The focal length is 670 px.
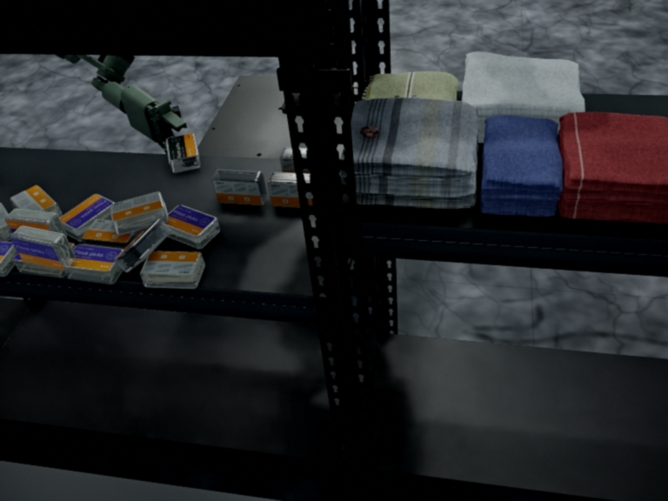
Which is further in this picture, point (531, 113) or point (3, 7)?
point (531, 113)

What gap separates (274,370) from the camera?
4.959 feet

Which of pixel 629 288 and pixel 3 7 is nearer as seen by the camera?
pixel 3 7

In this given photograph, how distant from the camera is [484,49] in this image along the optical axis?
9.034 feet

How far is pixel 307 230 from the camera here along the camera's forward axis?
91.6 cm

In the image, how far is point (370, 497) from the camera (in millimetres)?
1369

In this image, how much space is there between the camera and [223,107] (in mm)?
1850

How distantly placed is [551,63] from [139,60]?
2306mm

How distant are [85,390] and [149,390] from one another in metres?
0.15

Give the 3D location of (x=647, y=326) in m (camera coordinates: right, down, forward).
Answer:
(0.762, 0.185, 1.633)

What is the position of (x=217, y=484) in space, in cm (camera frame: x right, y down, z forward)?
(-24.5, 49.3, 141.8)

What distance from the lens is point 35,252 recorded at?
1.04m

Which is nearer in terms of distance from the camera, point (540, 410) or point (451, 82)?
point (451, 82)

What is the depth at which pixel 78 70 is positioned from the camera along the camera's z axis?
2916 millimetres

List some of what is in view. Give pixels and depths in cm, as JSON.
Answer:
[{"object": "blue towel", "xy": [518, 190], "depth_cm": 84.5}, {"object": "grey striped folded towels", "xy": [449, 128], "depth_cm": 90.1}, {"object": "grey striped towel", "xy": [469, 186], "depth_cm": 86.1}, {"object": "floss pick box", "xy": [23, 269], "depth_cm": 109.0}]

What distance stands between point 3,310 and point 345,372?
1064 millimetres

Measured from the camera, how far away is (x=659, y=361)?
1.46m

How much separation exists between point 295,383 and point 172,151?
0.57m
